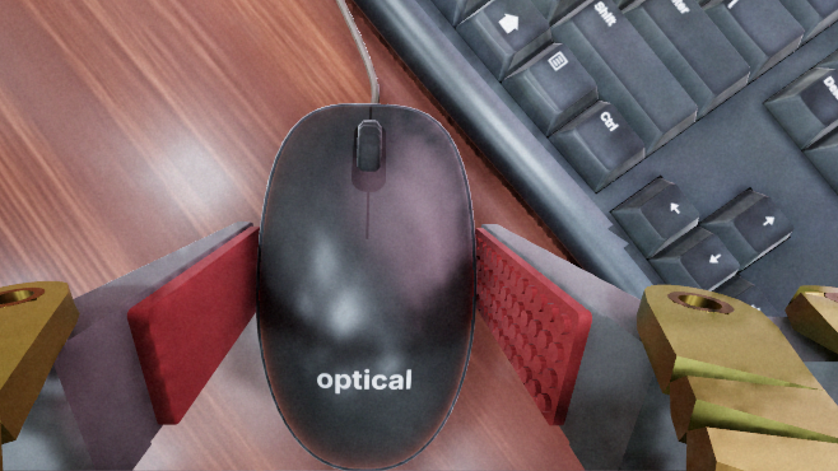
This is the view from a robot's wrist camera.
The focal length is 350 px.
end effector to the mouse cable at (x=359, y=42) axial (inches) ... 1.2
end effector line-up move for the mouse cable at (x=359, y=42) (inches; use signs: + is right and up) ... (-0.1, 2.5)
